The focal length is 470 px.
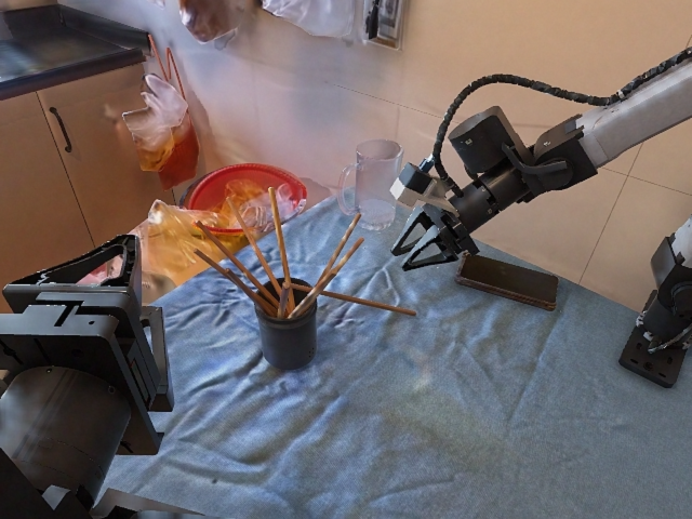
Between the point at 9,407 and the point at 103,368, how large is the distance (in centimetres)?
3.8

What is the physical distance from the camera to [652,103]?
1.687 feet

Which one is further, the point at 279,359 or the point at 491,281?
the point at 491,281

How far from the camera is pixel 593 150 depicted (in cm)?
55.4

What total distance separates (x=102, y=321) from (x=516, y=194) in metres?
0.544

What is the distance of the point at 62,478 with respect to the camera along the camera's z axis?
0.625ft

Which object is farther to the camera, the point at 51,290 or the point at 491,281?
the point at 491,281

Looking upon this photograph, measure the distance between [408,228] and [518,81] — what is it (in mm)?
232

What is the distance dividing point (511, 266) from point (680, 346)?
261mm

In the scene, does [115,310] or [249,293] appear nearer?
[115,310]

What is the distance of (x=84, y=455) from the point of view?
20.2cm

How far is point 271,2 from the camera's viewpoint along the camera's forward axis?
0.887 m

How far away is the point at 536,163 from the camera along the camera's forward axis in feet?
1.910

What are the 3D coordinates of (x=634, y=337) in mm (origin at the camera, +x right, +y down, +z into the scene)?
(422, 115, 690)

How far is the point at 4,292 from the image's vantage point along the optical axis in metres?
0.229

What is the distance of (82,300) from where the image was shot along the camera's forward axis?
8.81 inches

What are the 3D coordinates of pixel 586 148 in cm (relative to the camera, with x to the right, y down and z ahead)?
(28.4, -13.1, 55.5)
